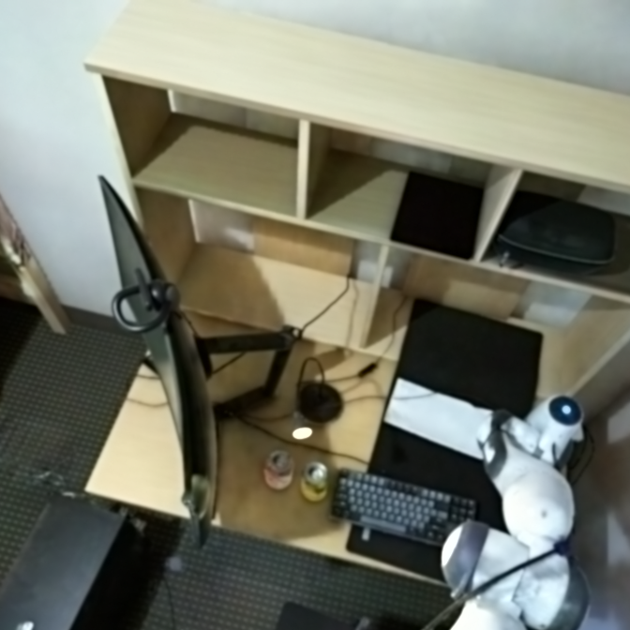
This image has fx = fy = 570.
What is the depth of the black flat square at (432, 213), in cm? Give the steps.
Actual size: about 18.1 cm
Edge pixels: (398, 205), (477, 225)
Size in the image = sqrt((477 - 398)^2 + (225 - 205)^2) = 81 px
Depth = focal length * actual size / size in the image = 570 * 18.1 / 81 = 127.4 cm
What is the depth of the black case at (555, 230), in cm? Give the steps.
Actual size: about 14.9 cm
Edge pixels: (552, 270), (559, 197)
Size in the image = sqrt((559 - 552)^2 + (270 - 197)^2) = 73 px
Depth = focal length * actual size / size in the image = 570 * 14.9 / 73 = 116.3 cm
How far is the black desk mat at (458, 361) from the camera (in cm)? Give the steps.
Actual size: about 40.3 cm
Edge pixels: (401, 347), (538, 381)
Size in the image = sqrt((538 - 401)^2 + (381 - 347)^2) = 141 px
Depth = focal length * actual size / size in the image = 570 * 40.3 / 141 = 162.9 cm
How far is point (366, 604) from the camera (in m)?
2.072
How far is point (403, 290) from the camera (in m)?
1.727
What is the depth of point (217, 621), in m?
2.009
